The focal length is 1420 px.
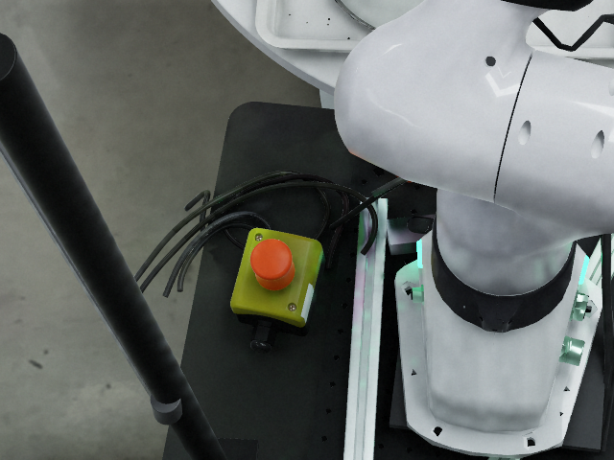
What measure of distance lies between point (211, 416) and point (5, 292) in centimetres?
109.1

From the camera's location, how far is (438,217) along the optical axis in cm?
110.2

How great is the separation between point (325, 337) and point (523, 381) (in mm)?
223

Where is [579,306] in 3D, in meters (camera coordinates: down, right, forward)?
(0.065, 0.232, 1.211)

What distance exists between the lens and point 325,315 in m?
1.341

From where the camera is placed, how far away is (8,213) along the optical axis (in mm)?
2379

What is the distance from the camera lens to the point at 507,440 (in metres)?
1.231

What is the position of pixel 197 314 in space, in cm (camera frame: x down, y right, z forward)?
(8.1, -10.4, 135.2)

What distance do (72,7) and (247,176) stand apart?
122.8 centimetres

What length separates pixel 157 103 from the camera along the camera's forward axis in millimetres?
2436

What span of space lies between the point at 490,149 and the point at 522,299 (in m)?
0.236

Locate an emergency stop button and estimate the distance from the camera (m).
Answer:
[276, 258], 1.265 m

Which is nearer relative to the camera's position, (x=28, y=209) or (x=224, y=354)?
(x=224, y=354)

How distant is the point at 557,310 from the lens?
1181 mm

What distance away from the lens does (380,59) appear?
3.144 feet

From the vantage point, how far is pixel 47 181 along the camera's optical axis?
2.316 ft

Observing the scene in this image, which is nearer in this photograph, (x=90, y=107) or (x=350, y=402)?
(x=350, y=402)

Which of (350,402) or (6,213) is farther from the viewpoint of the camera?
(6,213)
